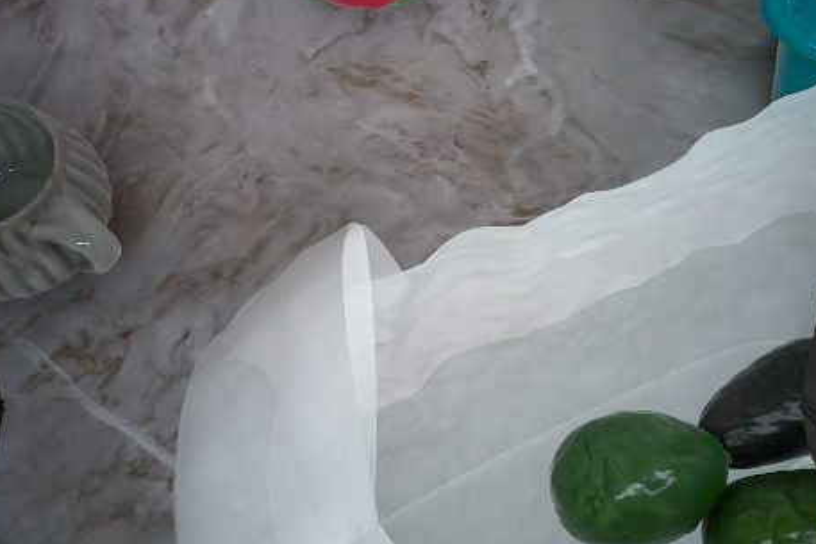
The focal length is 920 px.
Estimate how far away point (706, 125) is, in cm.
57.4
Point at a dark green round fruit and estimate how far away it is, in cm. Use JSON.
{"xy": [650, 484], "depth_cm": 40.8}
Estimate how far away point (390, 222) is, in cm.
53.5
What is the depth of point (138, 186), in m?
0.541
